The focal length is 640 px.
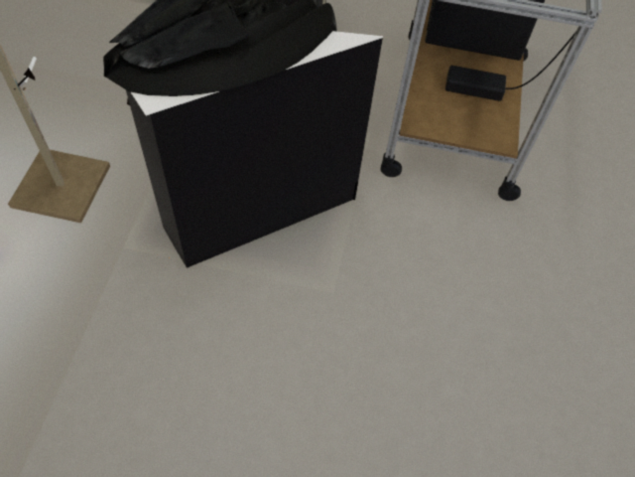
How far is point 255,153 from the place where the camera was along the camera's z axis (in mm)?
1258

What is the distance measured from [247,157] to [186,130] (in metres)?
0.171

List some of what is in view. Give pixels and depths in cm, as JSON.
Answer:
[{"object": "black jacket", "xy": [252, 44], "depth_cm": 110.0}]

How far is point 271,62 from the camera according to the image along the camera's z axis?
109.6 cm

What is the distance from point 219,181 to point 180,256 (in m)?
0.286

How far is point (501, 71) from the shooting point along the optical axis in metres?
1.622

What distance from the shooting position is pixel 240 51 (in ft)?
3.579

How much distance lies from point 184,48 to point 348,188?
1.947 ft

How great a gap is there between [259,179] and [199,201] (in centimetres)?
13.2

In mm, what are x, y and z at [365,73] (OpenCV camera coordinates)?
(93, -318, 1230)

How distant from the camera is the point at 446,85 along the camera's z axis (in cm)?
155.6

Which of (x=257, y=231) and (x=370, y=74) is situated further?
(x=257, y=231)

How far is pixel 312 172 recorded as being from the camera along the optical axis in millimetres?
1407

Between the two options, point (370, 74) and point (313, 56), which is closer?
point (313, 56)

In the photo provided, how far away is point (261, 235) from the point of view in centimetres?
151.0

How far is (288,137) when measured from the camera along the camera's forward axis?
4.164ft

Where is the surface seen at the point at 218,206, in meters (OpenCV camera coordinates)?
(-0.206, -0.067, 1.336)

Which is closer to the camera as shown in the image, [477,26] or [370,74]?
[370,74]
